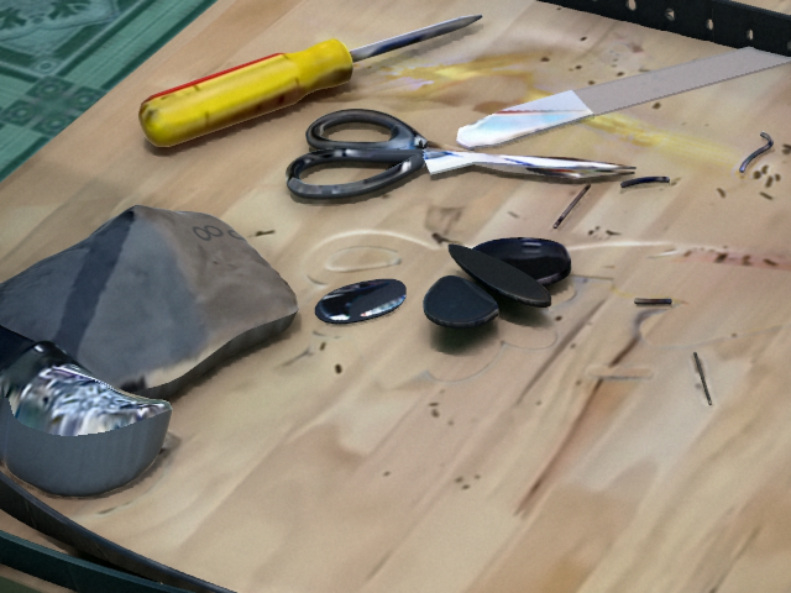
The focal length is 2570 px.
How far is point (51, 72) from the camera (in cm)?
240.3
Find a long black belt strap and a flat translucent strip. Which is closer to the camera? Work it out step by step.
Long black belt strap: at (83, 576), depth ≈ 102.7 cm
Flat translucent strip: at (658, 89), depth ≈ 127.4 cm
Depths: 102.7 < 127.4
Closer: long black belt strap
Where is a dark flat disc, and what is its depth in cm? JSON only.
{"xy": [475, 303], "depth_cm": 113.3}
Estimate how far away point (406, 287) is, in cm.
117.1
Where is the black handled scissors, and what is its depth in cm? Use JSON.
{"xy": [414, 157], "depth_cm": 123.9}
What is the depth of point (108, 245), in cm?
116.3
